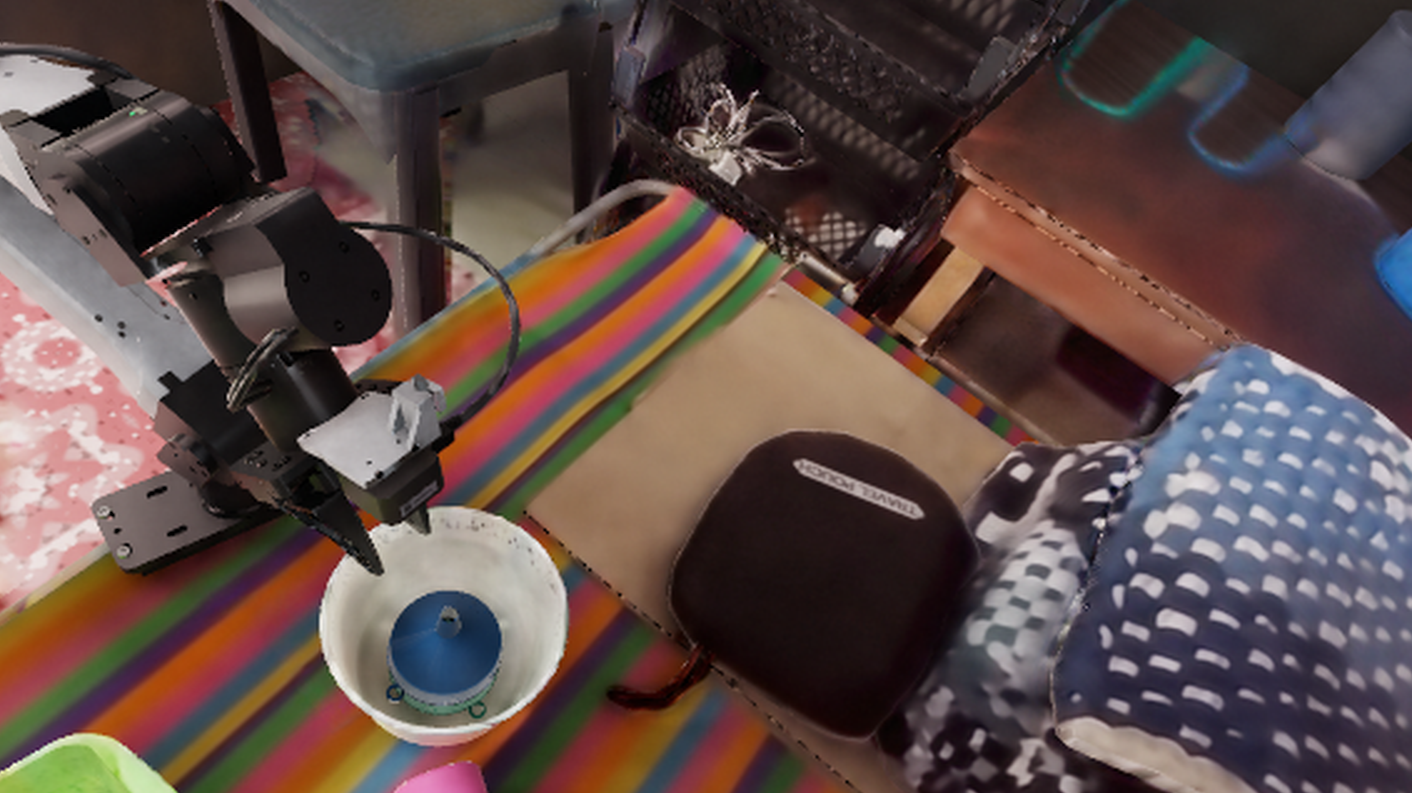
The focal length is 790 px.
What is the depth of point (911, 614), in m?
0.655
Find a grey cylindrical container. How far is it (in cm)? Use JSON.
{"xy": [1353, 138], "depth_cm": 91.9}
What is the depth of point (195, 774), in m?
0.550
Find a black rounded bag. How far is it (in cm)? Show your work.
Pixel: (849, 604)
Opposite edges: (686, 541), (925, 666)
Apparent size = √((925 − 686)² + (666 − 541)²) = 270 px
Real size ≈ 22.1 cm
Depth = focal length × real size / apparent size = 790 × 22.1 / 270 = 64.7 cm
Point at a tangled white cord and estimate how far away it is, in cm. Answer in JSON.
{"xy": [722, 163], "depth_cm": 104.7}
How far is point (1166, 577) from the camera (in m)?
0.534
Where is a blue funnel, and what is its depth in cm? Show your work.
Pixel: (427, 677)
Opposite edges: (386, 648), (500, 648)
Apparent size = 500 − 386 = 114 px
Real size ≈ 8.2 cm
Depth = focal length × real size / apparent size = 790 × 8.2 / 114 = 56.8 cm
